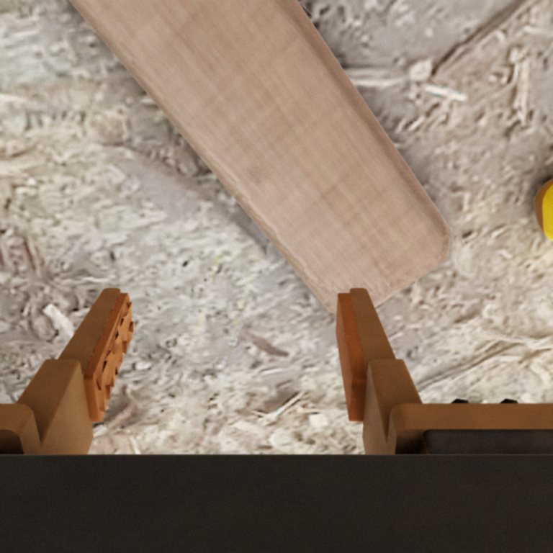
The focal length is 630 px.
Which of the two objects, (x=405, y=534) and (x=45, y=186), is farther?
(x=45, y=186)

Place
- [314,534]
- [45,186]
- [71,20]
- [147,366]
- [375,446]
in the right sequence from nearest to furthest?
1. [314,534]
2. [375,446]
3. [71,20]
4. [45,186]
5. [147,366]

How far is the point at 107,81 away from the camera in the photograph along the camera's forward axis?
18.6cm

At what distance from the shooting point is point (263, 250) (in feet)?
0.70

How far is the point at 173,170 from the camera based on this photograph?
0.20 m

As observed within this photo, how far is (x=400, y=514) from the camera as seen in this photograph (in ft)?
0.25

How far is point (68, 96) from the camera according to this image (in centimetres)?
18.7

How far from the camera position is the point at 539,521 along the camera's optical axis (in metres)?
0.07

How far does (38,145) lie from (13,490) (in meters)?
0.14

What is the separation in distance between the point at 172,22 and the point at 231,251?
0.08 m

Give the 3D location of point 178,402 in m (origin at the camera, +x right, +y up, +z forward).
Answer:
(-0.037, -0.048, 0.239)

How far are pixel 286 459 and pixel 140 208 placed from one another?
0.14m

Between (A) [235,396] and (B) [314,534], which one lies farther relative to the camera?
(A) [235,396]

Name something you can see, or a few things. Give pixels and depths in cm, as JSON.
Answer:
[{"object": "wood shavings", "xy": [253, 429], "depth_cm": 24.6}, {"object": "brown wood strip", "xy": [226, 64], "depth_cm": 16.9}]

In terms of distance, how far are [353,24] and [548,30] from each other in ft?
0.20

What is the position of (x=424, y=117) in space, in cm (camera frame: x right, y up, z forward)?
(4.7, 5.0, 19.7)

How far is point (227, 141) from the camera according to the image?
0.585ft

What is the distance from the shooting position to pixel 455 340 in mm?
236
